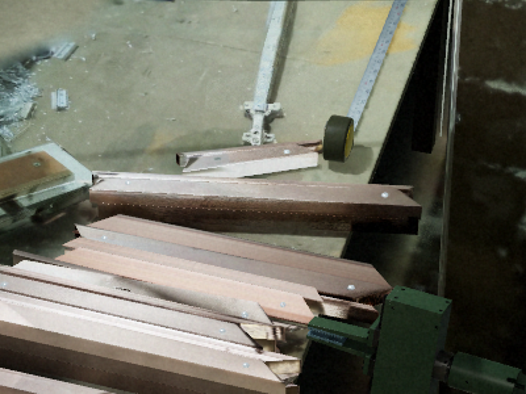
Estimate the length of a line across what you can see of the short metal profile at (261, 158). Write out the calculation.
Actual size ≈ 18.3 cm
Opposite edges: (184, 166), (317, 154)
Size in pixels = √((317 - 184)² + (166 - 154)²) = 134 px
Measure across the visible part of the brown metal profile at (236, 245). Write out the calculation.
Actual size ≈ 37.3 cm
Opposite edges: (102, 219), (381, 275)
Size in pixels = √((381 - 102)² + (275 - 219)²) = 285 px
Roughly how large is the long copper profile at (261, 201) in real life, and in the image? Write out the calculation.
Actual size ≈ 43.4 cm
Opposite edges: (89, 193), (422, 210)
Size in pixels = √((422 - 89)² + (210 - 193)²) = 333 px
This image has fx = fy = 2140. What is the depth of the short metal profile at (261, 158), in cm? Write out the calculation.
Distance = focal length · actual size / size in pixels = 2140 · 18.3 / 134 = 292.3 cm
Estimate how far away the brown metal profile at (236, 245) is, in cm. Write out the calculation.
Distance = focal length · actual size / size in pixels = 2140 · 37.3 / 285 = 280.1 cm
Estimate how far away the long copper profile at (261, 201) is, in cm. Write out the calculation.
Distance = focal length · actual size / size in pixels = 2140 · 43.4 / 333 = 278.9 cm
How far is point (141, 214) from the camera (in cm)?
281.4
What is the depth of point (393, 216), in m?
2.787
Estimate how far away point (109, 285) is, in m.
2.638
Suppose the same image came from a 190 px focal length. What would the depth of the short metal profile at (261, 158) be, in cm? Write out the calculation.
Distance = focal length · actual size / size in pixels = 190 · 18.3 / 134 = 25.9 cm
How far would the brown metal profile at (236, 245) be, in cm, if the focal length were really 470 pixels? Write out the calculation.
Distance = focal length · actual size / size in pixels = 470 · 37.3 / 285 = 61.5 cm
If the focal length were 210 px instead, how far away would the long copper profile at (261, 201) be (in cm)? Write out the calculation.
Distance = focal length · actual size / size in pixels = 210 · 43.4 / 333 = 27.4 cm
